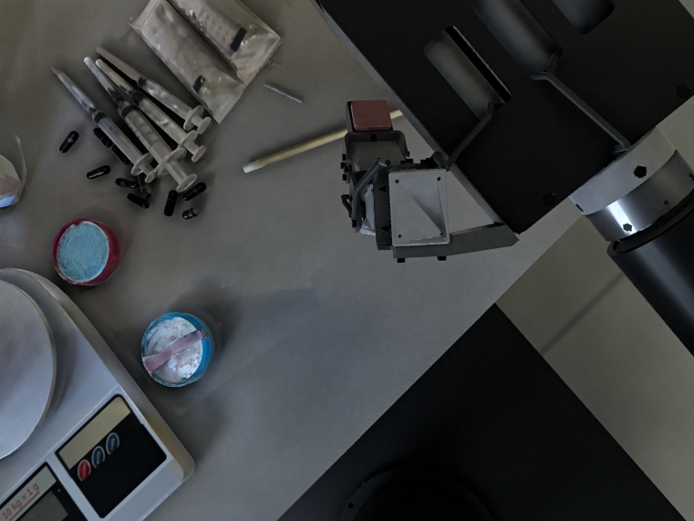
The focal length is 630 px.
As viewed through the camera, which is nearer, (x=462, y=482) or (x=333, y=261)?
(x=333, y=261)

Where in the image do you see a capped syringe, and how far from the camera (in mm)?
[127, 147], 477 mm

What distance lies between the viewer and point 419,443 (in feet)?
2.52

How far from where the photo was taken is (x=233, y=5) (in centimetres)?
46.6

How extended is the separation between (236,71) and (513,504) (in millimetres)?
576

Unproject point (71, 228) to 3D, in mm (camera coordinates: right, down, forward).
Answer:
(-210, -24, 479)

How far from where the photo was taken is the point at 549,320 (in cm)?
113.3

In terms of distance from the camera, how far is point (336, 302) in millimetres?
443

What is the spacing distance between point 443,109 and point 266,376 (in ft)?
0.85

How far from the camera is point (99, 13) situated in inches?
19.88

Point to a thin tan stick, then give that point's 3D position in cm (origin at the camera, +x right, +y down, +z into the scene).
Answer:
[251, 166], at (-7.0, -6.9, 45.9)

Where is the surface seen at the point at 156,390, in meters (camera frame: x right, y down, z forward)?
(-0.142, 0.097, 0.468)

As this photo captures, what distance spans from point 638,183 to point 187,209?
0.33 metres

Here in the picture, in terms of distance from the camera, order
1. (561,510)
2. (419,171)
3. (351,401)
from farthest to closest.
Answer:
(561,510) → (351,401) → (419,171)

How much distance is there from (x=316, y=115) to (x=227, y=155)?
74mm

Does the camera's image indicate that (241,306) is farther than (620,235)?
Yes

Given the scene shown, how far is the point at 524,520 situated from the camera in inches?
28.89

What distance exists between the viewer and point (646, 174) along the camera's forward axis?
250mm

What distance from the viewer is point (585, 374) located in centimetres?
111.2
